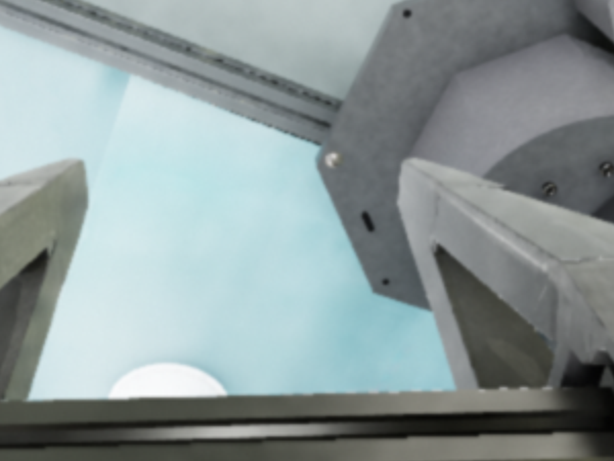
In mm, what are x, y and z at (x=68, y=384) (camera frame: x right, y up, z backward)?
(-155, -98, -515)

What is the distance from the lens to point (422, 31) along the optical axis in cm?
33.3

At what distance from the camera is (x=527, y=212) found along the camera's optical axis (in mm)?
118

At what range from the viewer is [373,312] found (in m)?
0.490

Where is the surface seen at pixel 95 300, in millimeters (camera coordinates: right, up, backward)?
(-129, -41, -477)

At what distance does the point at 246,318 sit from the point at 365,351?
0.081 m

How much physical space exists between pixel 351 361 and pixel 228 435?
434 millimetres

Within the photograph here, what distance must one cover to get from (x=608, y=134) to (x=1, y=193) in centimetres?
22.7

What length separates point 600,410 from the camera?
3.39 inches

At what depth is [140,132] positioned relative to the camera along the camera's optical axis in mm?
412

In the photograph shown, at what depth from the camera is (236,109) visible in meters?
0.381

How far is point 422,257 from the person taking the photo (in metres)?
0.153

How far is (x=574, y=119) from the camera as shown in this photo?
0.285 m

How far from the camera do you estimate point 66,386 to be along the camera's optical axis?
516 mm

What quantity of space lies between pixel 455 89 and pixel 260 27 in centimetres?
11.1

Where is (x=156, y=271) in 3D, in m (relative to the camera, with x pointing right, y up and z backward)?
(-0.090, -0.023, -0.466)
